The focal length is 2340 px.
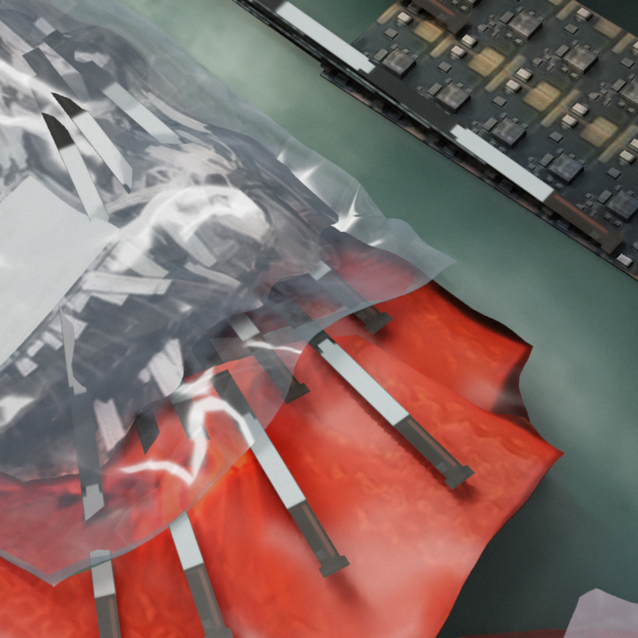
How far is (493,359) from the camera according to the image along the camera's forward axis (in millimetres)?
669

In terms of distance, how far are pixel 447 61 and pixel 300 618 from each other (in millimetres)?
205

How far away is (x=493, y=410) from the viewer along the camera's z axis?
2.170 ft

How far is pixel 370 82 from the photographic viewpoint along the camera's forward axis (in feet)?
2.399

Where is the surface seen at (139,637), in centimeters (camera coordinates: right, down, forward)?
(-4.8, 8.5, 62.4)

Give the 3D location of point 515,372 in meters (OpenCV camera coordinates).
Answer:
(0.056, 0.015, 0.666)

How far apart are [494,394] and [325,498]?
0.059 metres

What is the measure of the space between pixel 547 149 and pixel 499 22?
0.172 feet

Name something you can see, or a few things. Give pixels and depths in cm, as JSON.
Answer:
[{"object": "flat cable", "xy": [596, 230], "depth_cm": 70.2}]

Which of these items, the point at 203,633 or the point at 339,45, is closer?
the point at 203,633

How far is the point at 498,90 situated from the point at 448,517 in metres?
0.166

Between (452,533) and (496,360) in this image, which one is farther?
(496,360)

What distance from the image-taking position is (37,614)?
623 millimetres

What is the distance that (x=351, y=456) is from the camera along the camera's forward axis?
65.3 centimetres

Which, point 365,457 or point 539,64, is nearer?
point 365,457

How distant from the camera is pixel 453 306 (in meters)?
0.684

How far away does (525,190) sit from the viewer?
0.710 metres

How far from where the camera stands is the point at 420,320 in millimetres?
675
